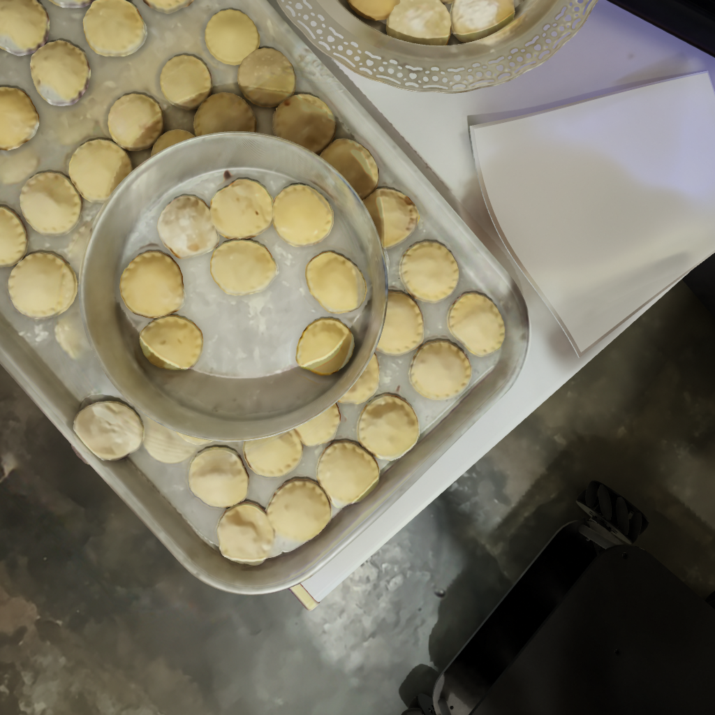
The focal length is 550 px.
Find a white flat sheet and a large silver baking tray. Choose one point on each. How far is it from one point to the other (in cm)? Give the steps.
White flat sheet: at (581, 177), depth ~ 53.1 cm
Large silver baking tray: at (59, 369), depth ~ 50.2 cm
Gap across the image ~ 52.3 cm
Depth gap = 53.1 - 50.2 = 2.9 cm
Total distance = sqrt(gap across the image**2 + depth gap**2) = sqrt(52.3**2 + 2.9**2) = 52.4 cm
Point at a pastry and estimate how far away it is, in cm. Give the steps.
Pixel: (67, 75)
Edge pixels: (52, 41), (69, 105)
Apparent size = sqrt((69 - 52)**2 + (105 - 41)**2) = 66 px
Actual size ~ 5.8 cm
Depth = focal length * actual size / apparent size = 550 * 5.8 / 66 = 48.3 cm
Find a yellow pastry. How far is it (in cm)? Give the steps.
Pixel: (236, 274)
Edge pixels: (210, 267), (278, 267)
Apparent size = 278 - 210 = 68 px
Actual size ~ 6.0 cm
Depth = focal length * actual size / apparent size = 550 * 6.0 / 68 = 48.5 cm
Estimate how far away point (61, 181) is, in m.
0.500
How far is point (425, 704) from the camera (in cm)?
124.8
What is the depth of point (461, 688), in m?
1.195
